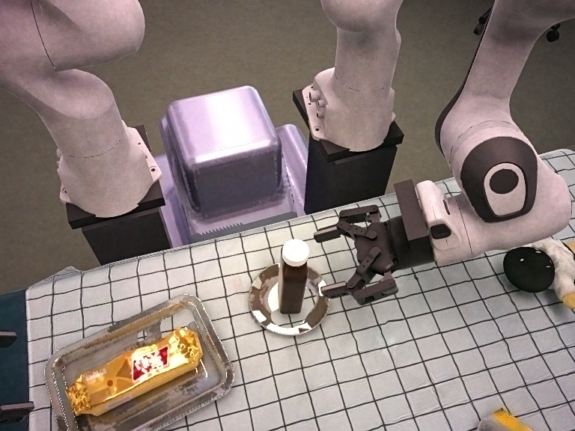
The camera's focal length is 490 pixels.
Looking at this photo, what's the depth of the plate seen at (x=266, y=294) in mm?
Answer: 821 millimetres
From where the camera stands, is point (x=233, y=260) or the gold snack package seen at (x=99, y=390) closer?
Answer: The gold snack package seen at (x=99, y=390)
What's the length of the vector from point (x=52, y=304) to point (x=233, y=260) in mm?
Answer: 302 millimetres
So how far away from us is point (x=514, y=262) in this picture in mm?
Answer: 797 millimetres
